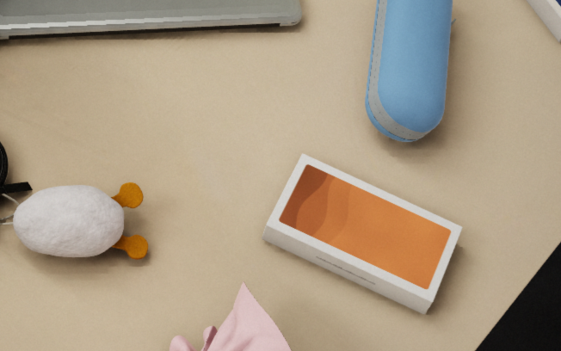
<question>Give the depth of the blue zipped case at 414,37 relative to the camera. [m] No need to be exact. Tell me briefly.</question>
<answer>Around 1.23 m.</answer>
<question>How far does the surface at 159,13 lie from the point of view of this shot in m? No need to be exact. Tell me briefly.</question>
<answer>1.26 m.</answer>
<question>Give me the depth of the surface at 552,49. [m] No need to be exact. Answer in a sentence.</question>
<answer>The camera is 1.35 m from the surface at 552,49.</answer>
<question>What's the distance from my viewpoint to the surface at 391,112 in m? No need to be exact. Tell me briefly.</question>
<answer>Somewhere near 1.20 m.</answer>
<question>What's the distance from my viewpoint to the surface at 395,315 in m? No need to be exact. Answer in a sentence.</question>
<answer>Its depth is about 1.15 m.</answer>
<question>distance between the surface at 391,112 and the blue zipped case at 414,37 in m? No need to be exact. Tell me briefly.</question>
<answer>Just about 0.09 m.</answer>
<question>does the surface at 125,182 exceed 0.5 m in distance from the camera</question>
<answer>Yes</answer>
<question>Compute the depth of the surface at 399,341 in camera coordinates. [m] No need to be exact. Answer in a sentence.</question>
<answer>The camera is 1.14 m from the surface at 399,341.</answer>
